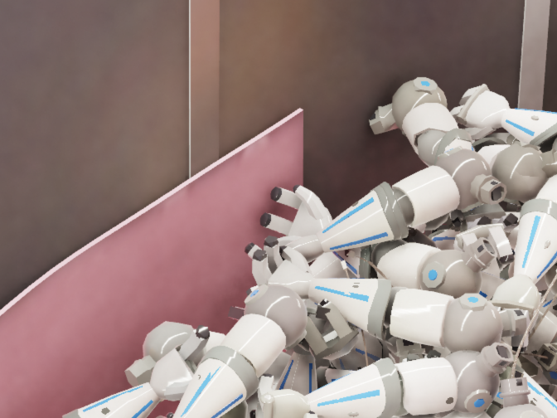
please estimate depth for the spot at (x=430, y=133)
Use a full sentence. The image puts the spot at (x=430, y=133) at a depth of 2.05 meters.
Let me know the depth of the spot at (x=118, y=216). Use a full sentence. From where the picture was taken, the spot at (x=118, y=216) is about 1.93 meters away.
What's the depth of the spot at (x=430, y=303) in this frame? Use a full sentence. From the lens, the spot at (x=430, y=303) is about 1.90 meters away.
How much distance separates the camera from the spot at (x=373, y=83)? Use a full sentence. The distance between the camera and the spot at (x=373, y=83) comes out to 2.08 meters.
